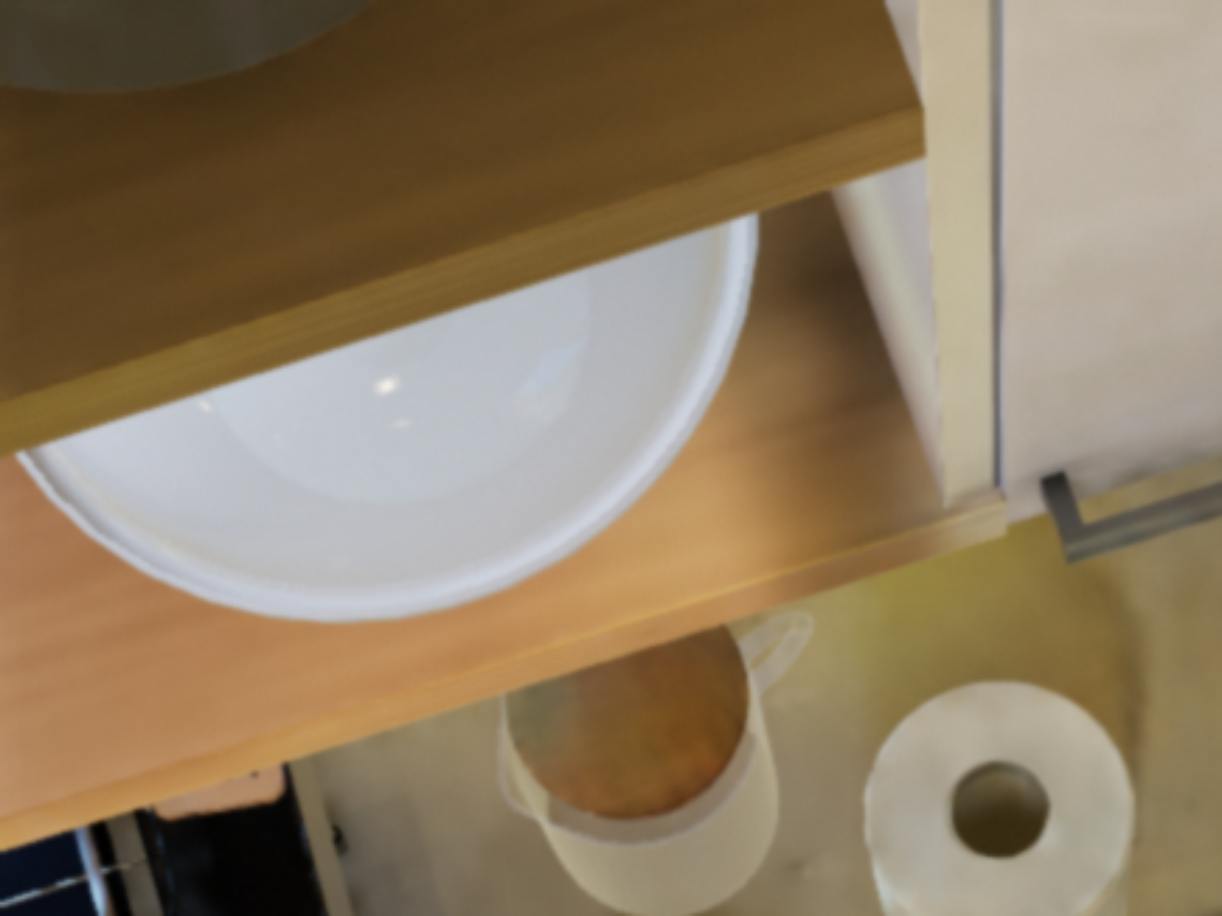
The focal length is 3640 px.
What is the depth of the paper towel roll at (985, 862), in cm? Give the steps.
True size ≈ 11.1 cm
Opposite edges: (870, 862), (1132, 862)
Apparent size = 1132 − 870 = 262 px
Distance = focal length × true size / apparent size = 3640 × 11.1 / 262 = 154.2 cm
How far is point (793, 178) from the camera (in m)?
0.995
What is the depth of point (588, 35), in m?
0.986
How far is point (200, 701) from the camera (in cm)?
131.9
